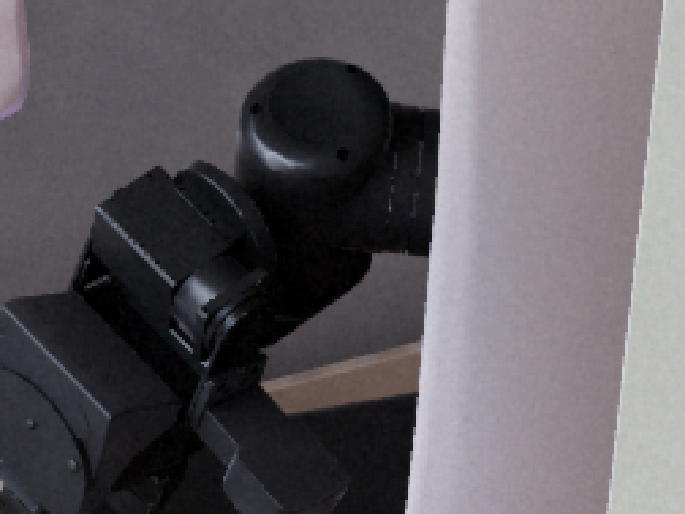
<question>Does point 164,490 lie beyond 1.5 m of the camera? Return a boolean.</question>
<answer>True</answer>
<question>Let me know whether point 139,507 is farther from the camera than 6 m. Return a boolean.</question>
<answer>False</answer>
<question>Compute the depth of point 142,257 in camera coordinates. Round it.</question>
<answer>2.4 m.</answer>
<question>distance from camera to point 202,406? Round it.</question>
<answer>I'd say 2.4 m.</answer>
<question>Estimate depth: point 265,344. Round it.</question>
<answer>That's 2.5 m.</answer>
